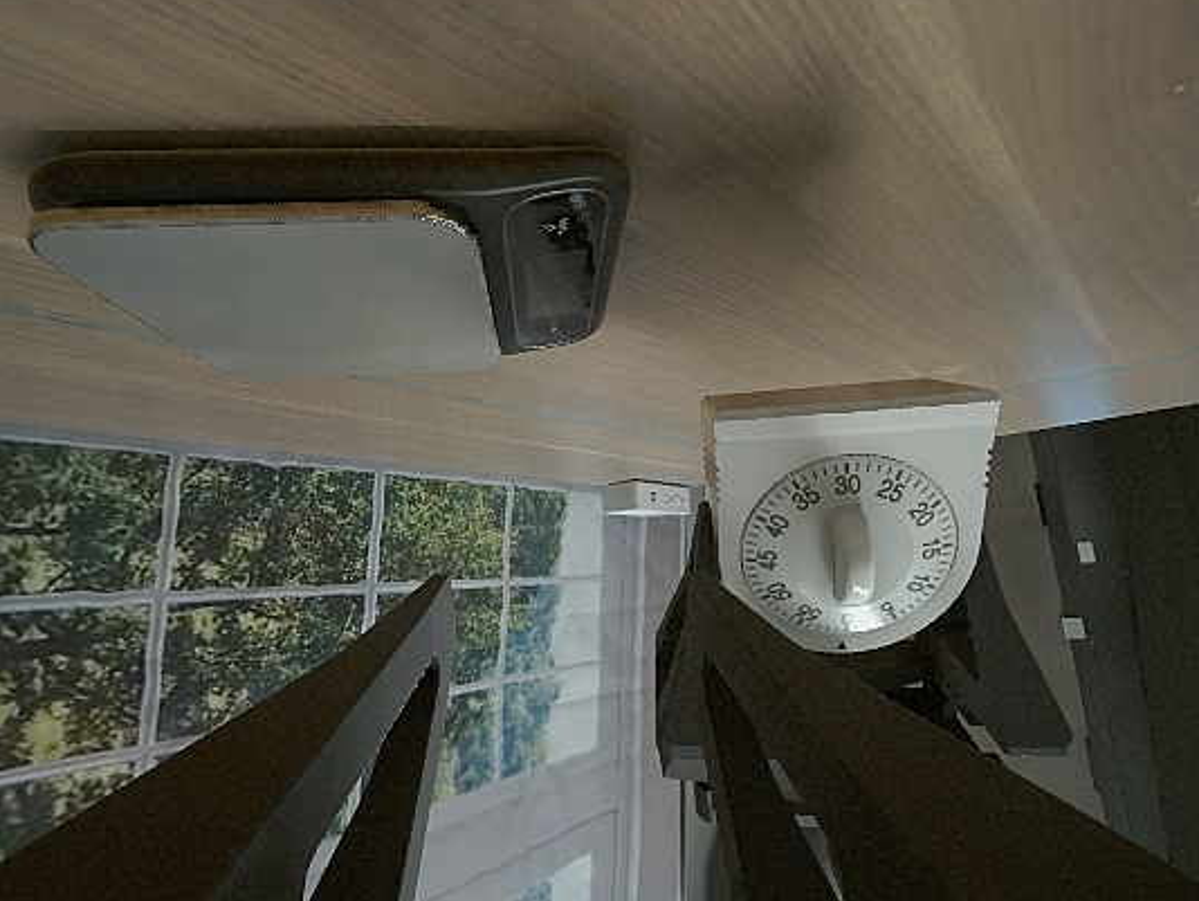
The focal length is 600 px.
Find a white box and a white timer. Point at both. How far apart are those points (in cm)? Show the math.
White box: pixel (652, 495), depth ~ 91.6 cm
White timer: pixel (838, 481), depth ~ 17.8 cm
Offset in the image plane ~ 6.9 cm
Depth offset = 91.6 - 17.8 = 73.8 cm
Straight-line distance = sqrt(offset in the image plane**2 + depth offset**2) = sqrt(6.9**2 + 73.8**2) = 74.1 cm
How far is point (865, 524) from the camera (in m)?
0.175
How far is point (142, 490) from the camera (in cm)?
55.0
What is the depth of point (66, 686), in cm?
50.1
